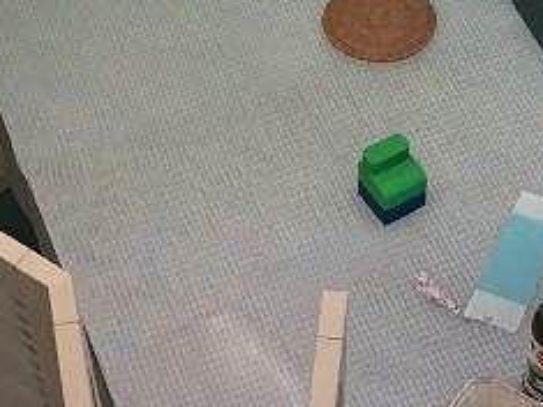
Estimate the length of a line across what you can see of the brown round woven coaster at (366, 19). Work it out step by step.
True size ≈ 16.0 cm
Edges: (321, 19), (436, 19)
Size in pixels = 436 − 321 = 115 px
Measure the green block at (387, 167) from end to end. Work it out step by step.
True size ≈ 8.1 cm
Edges: (375, 143), (404, 200)
Size in pixels = √((404 − 375)² + (200 − 143)²) = 64 px
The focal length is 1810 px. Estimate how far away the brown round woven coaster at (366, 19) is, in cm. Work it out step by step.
Depth = focal length × true size / size in pixels = 1810 × 16.0 / 115 = 251.8 cm
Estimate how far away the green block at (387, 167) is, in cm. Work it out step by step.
Depth = focal length × true size / size in pixels = 1810 × 8.1 / 64 = 229.1 cm
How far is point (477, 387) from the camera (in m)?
2.09
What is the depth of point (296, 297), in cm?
223.5
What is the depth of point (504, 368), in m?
2.15
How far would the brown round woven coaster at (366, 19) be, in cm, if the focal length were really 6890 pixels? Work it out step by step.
Depth = focal length × true size / size in pixels = 6890 × 16.0 / 115 = 958.6 cm
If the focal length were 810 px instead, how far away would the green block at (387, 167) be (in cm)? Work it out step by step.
Depth = focal length × true size / size in pixels = 810 × 8.1 / 64 = 102.5 cm
